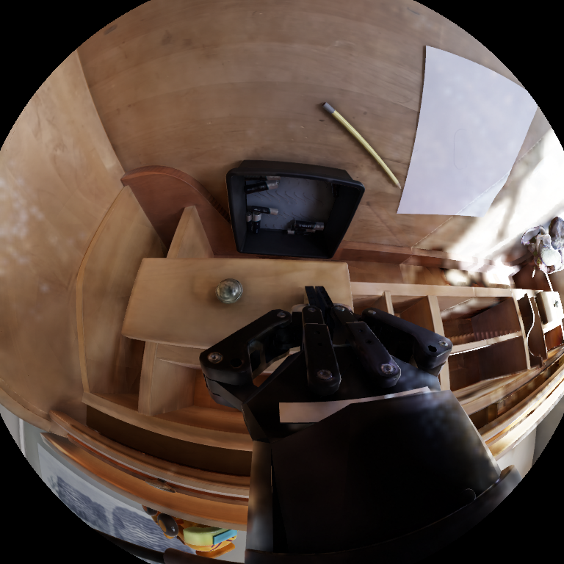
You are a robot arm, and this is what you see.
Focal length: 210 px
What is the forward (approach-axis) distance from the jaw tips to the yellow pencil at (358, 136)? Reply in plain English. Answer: 4.0 inches ahead.
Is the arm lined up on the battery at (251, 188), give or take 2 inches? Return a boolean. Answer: False
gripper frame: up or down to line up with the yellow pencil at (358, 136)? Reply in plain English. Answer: In the gripper's own frame, the vertical direction toward the yellow pencil at (358, 136) is up.
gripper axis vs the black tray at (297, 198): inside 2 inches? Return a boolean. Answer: False
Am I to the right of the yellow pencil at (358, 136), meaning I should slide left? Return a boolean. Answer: False
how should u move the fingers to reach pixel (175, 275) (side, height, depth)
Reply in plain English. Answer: Go 4.9 inches left, 0.5 inches up and 0.8 inches forward.
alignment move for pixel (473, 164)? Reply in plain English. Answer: Go 10.7 inches right and 6.7 inches up.
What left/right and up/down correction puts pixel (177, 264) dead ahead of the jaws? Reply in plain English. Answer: Approximately 4.9 inches left and 0.8 inches up.
